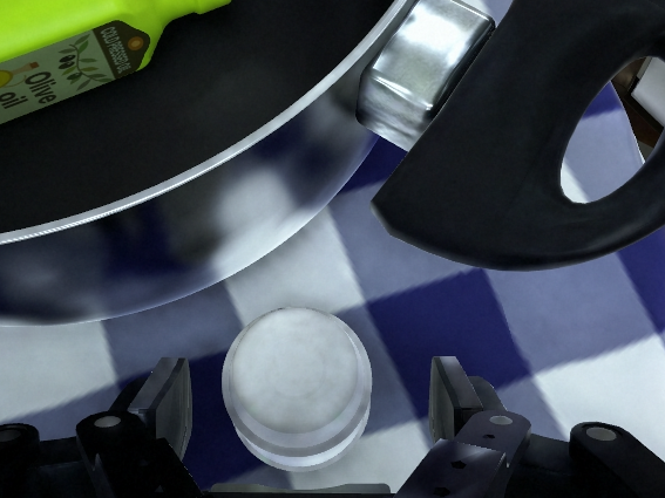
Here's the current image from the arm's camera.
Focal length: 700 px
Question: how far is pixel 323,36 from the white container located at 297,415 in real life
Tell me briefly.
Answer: Around 15.9 cm.

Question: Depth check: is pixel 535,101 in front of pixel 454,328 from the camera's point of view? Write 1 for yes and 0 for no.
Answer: 1

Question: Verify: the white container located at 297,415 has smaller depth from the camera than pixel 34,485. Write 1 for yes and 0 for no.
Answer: 0

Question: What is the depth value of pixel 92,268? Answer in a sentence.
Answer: It's 15.5 cm away.

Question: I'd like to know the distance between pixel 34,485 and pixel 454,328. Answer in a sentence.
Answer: That's roughly 14.3 cm.

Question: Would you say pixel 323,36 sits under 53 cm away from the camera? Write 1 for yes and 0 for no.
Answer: 1

